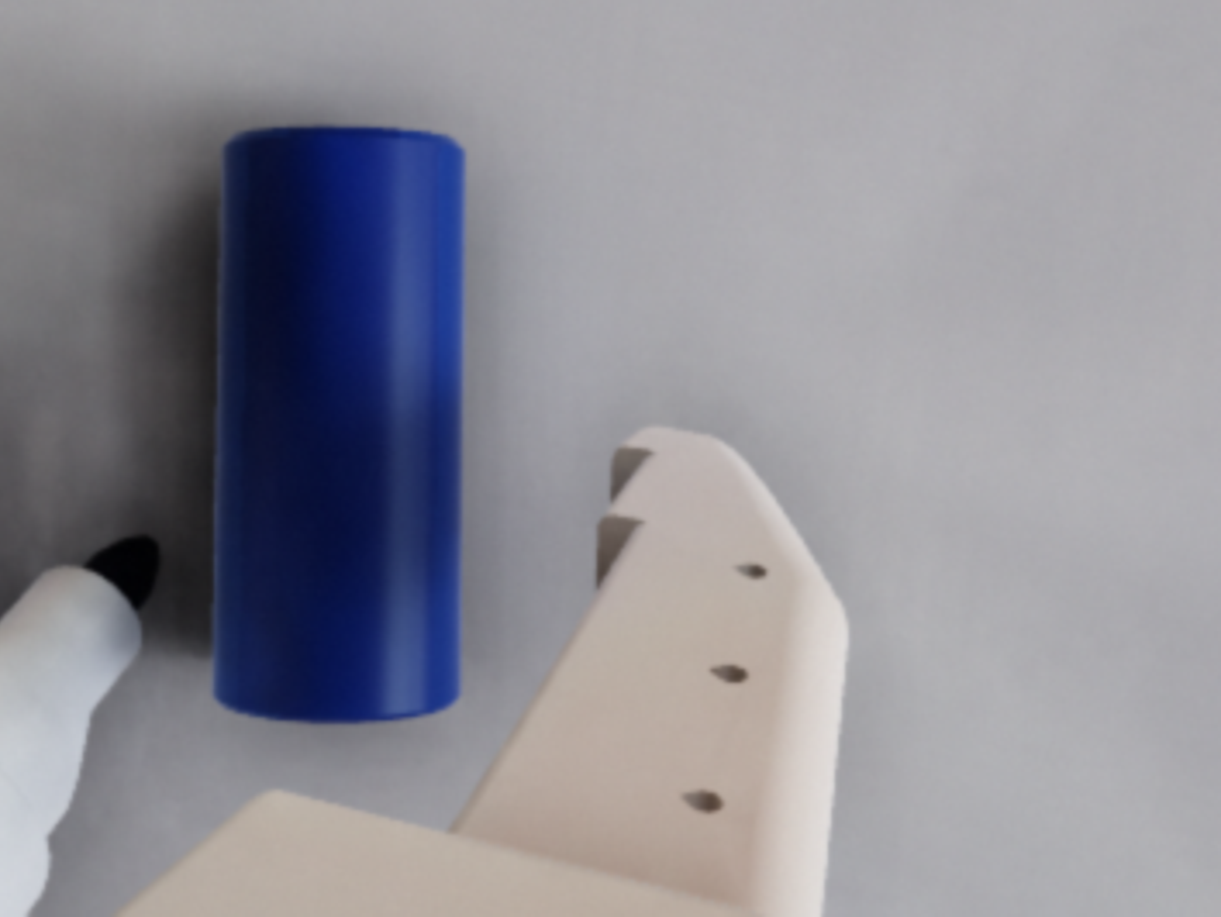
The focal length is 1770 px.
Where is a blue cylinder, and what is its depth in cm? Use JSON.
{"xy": [370, 225], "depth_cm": 11.1}
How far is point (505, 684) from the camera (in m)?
0.127
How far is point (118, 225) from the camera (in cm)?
12.7
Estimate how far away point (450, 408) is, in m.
0.115
